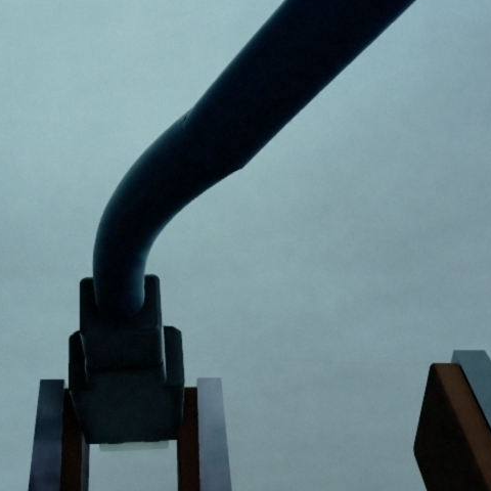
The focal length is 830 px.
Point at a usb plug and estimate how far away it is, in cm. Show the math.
Pixel: (107, 361)
Opposite edges: (68, 366), (183, 360)
Span in pixels = √((183 - 68)² + (366 - 360)²) = 115 px
True span ≈ 1.5 cm
Depth = focal length · true span / span in pixels = 830 · 1.5 / 115 = 10.8 cm
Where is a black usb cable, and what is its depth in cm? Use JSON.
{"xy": [176, 165], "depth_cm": 6.3}
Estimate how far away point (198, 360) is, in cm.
33.8
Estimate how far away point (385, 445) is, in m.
0.373
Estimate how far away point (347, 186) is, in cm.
28.4
